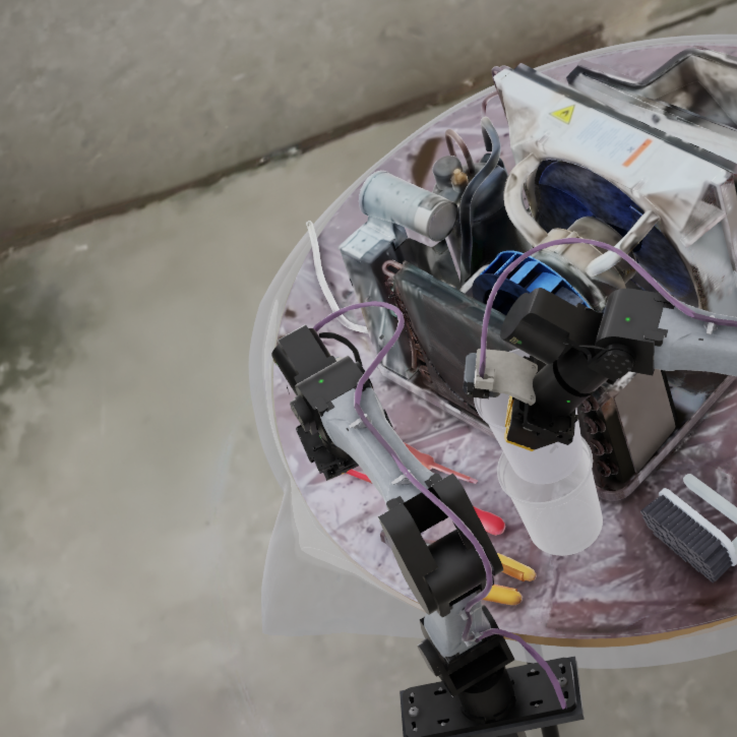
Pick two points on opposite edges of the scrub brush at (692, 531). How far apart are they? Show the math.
True size ≈ 8.7 cm
Edge pixels: (676, 553), (720, 495)
Apparent size = √((720 - 676)² + (553 - 495)²) = 73 px
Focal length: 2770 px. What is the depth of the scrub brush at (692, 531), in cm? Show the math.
Depth = focal length × true size / apparent size = 2770 × 8.7 / 73 = 330.1 cm
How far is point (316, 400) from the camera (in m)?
2.956
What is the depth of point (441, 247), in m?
3.385
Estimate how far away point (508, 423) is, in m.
3.065
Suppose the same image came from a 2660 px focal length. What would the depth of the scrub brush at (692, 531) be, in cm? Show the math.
Depth = focal length × true size / apparent size = 2660 × 8.7 / 73 = 317.0 cm
